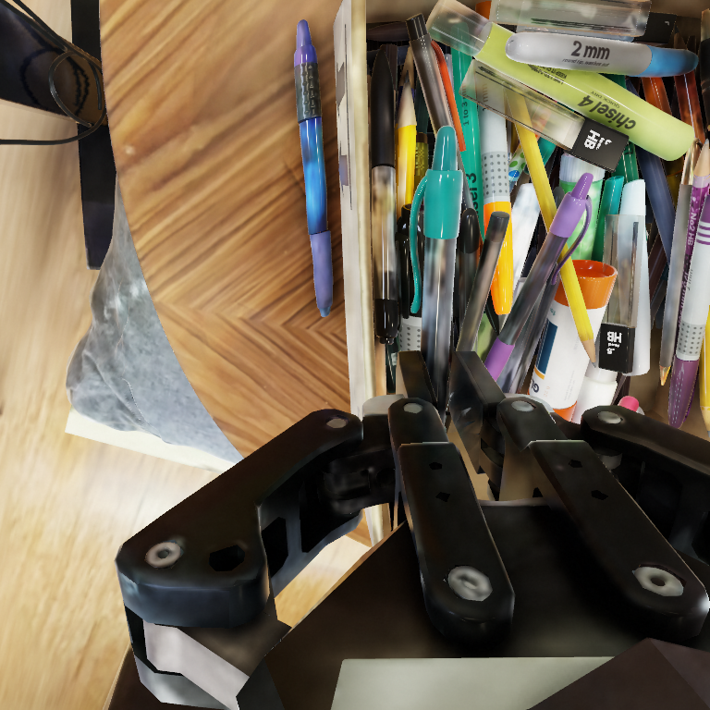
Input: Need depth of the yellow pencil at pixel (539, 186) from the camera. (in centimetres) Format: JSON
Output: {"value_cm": 23.9}
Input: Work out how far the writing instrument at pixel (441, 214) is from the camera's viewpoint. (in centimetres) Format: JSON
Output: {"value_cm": 14.4}
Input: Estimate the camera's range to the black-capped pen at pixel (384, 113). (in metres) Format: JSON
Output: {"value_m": 0.221}
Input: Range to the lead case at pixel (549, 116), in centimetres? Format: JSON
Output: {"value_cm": 22.9}
